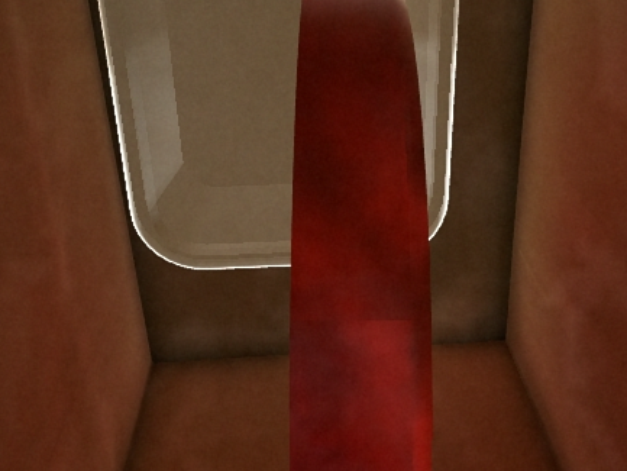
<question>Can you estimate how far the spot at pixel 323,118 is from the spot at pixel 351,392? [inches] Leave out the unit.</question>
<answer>1.6</answer>
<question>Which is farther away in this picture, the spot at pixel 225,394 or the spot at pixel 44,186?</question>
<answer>spot at pixel 225,394</answer>
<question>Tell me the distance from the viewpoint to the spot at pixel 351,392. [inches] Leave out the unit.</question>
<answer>3.8</answer>
